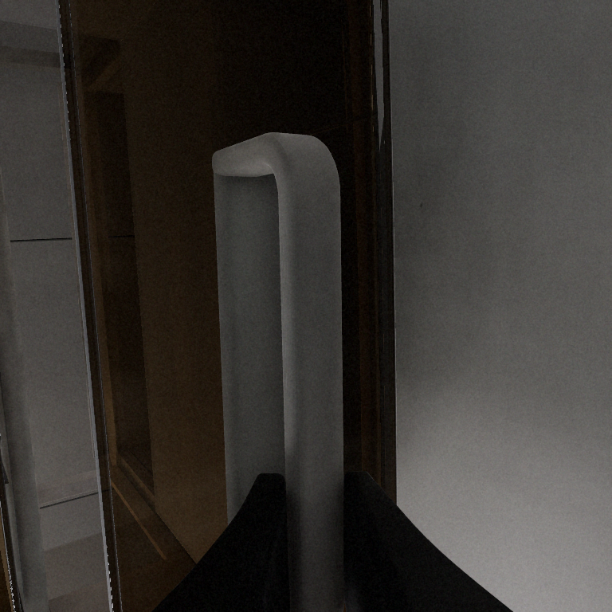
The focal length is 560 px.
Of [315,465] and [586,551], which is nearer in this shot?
[315,465]

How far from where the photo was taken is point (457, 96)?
25.5cm

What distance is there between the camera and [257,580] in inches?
2.94

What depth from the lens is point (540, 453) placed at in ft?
0.784

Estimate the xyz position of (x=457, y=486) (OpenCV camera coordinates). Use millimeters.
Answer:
(77, 92, 283)

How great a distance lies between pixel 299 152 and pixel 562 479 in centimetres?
19.9

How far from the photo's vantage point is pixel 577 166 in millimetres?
212

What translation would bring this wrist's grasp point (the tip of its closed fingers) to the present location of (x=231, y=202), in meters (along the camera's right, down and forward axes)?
(-0.018, -0.065, 0.006)

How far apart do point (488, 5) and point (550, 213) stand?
9.4 centimetres

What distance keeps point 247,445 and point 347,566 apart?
0.038 m

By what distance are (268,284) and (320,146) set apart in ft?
0.128

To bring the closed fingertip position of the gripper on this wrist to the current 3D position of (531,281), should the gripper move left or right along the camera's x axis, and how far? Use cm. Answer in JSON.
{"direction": "right", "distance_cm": 9.3}

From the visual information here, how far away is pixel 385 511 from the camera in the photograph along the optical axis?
9.3 cm

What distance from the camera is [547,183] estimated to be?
22.3cm

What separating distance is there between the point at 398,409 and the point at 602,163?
0.166 metres

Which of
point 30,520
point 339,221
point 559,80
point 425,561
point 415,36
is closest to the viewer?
point 425,561

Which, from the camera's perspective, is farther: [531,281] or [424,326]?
[424,326]

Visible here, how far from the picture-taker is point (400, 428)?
1.033ft

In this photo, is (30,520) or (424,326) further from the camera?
(424,326)

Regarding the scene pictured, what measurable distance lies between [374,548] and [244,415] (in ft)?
0.175

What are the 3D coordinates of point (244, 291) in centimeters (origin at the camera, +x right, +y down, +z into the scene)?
(-1.4, -0.3, 12.5)

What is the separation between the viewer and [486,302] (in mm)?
254

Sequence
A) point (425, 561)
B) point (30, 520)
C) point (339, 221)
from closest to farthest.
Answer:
point (425, 561)
point (339, 221)
point (30, 520)

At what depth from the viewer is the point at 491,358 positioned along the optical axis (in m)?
0.256

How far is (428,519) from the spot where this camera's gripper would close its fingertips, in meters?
0.212

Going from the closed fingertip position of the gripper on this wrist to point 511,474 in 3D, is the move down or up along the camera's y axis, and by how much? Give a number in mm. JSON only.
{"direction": "down", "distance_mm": 35}

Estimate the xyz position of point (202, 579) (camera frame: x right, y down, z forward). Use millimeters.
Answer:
(-14, 37, 75)
